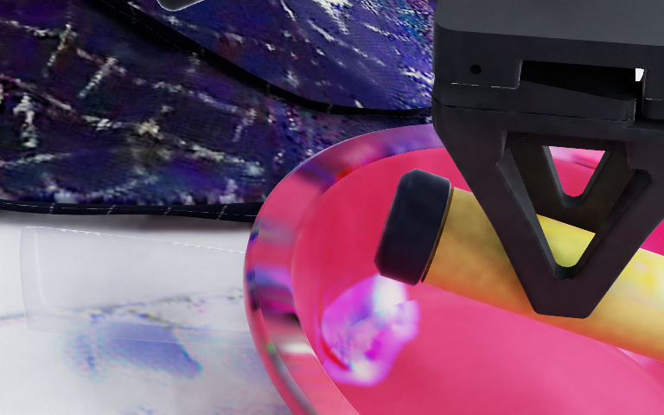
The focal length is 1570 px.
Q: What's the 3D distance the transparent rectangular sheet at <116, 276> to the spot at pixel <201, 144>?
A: Around 6.7cm.
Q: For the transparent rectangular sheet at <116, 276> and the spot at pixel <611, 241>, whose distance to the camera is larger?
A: Probably the transparent rectangular sheet at <116, 276>.
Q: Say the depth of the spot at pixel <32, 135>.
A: I'd say 50.5cm.
